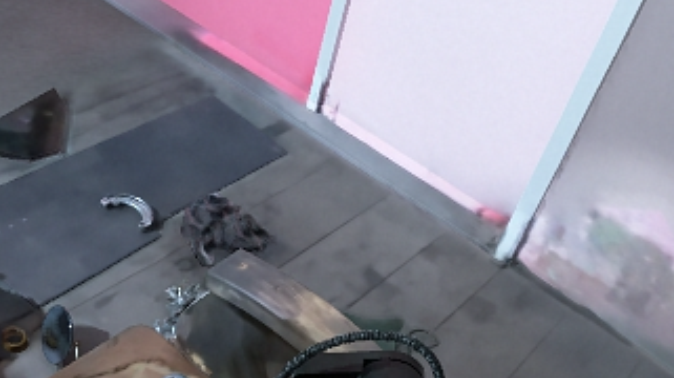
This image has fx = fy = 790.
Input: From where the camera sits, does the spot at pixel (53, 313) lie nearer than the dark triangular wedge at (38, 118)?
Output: Yes
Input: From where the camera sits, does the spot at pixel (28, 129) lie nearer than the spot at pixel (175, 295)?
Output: No
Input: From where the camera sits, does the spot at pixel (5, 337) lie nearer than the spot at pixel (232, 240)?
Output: Yes
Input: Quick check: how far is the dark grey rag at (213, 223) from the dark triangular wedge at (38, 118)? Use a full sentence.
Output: Going straight from the dark grey rag at (213, 223) to the dark triangular wedge at (38, 118) covers 2.1 feet.
